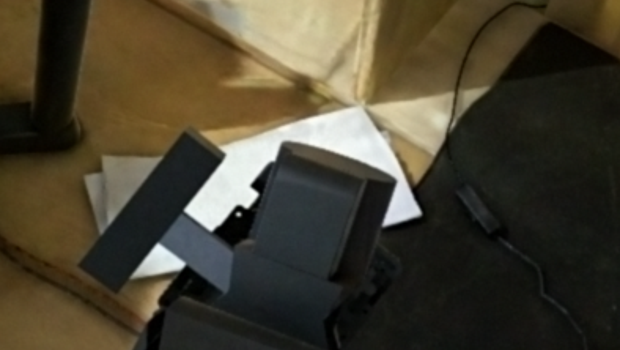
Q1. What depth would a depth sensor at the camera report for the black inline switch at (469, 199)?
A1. From the lens, the black inline switch at (469, 199) is about 848 millimeters away.

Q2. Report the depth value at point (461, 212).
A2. Relative to the camera, point (461, 212) sits at a depth of 867 millimeters.

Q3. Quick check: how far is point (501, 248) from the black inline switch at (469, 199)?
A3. The segment joining point (501, 248) and the black inline switch at (469, 199) has a length of 56 millimeters.

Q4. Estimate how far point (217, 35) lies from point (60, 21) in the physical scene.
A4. The 3D distance between point (60, 21) and point (217, 35) comes to 262 millimeters.

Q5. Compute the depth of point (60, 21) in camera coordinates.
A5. Looking through the camera, point (60, 21) is about 749 millimeters away.

